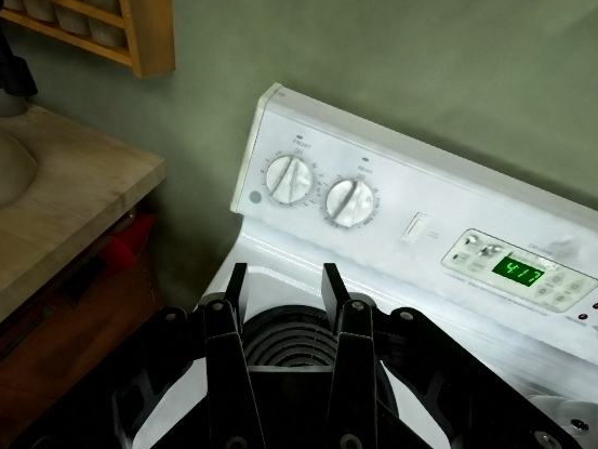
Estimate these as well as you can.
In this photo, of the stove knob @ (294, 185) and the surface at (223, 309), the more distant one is the stove knob @ (294, 185).
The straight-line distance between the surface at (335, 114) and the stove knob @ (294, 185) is 0.09 m.
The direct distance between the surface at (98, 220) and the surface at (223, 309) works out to 0.43 m.
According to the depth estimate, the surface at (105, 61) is 0.41 m from the camera.
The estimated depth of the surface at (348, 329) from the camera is 0.10 m.
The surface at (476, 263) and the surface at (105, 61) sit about 0.62 m from each other.
